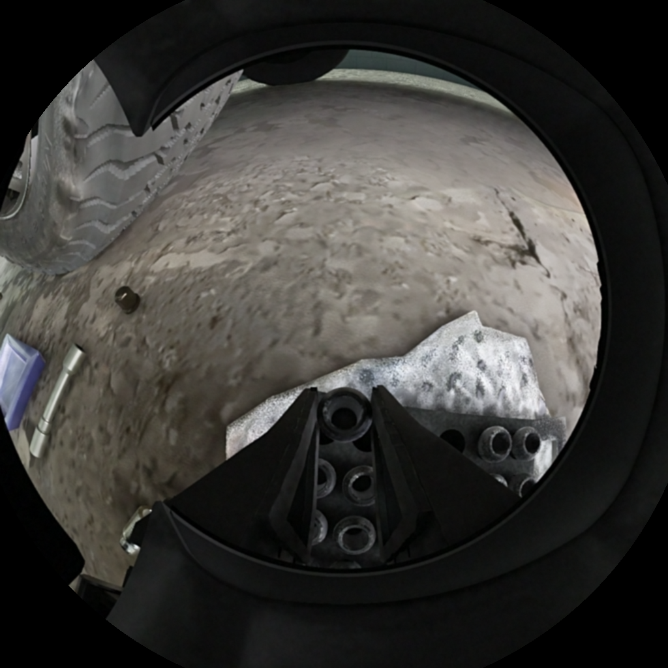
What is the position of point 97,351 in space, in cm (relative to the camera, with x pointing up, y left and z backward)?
(-1.9, 25.4, -18.6)

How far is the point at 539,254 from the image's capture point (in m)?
0.23

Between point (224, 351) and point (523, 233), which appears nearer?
point (224, 351)

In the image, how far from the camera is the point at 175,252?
0.24m

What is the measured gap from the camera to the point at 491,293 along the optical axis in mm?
201

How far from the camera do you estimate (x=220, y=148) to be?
40.8 centimetres

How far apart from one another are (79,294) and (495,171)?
726 mm

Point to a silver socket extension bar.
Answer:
(71, 359)

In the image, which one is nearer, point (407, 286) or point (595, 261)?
point (407, 286)

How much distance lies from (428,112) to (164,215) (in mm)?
817

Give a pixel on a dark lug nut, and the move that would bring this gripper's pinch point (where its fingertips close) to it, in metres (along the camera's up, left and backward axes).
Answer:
(132,301), offset (0.059, 0.209, -0.096)

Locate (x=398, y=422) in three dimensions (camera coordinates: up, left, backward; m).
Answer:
(-0.024, -0.018, -0.065)

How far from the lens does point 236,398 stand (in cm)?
16.5

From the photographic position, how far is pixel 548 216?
27.4cm

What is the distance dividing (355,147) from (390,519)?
18.97 inches

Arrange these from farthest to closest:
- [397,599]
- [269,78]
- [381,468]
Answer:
[269,78]
[381,468]
[397,599]

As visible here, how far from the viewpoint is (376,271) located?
214mm

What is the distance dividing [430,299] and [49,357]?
474mm

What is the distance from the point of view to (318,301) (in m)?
0.20
